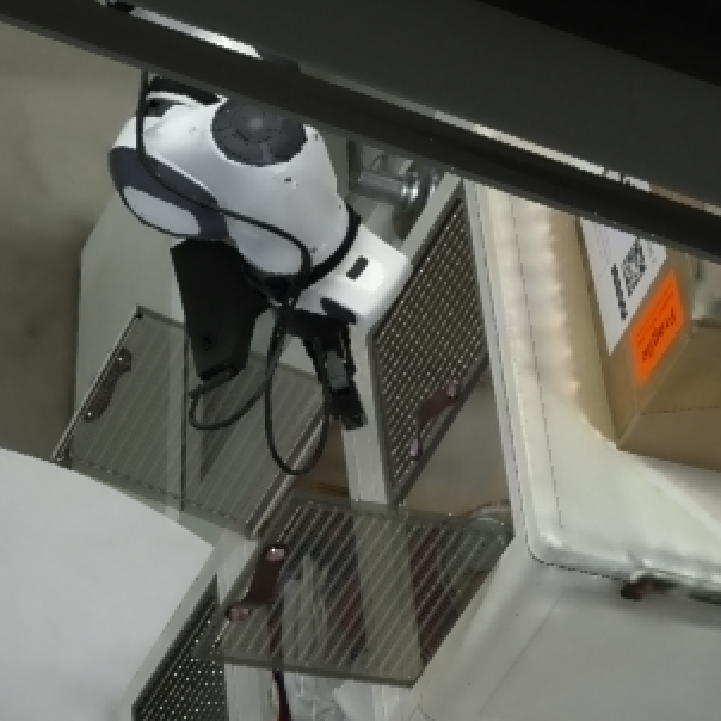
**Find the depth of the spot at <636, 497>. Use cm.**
346

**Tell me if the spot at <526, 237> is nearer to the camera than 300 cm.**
Nope.

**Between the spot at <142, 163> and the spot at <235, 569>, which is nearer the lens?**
spot at <142, 163>

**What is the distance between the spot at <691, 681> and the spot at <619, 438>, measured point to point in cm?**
21

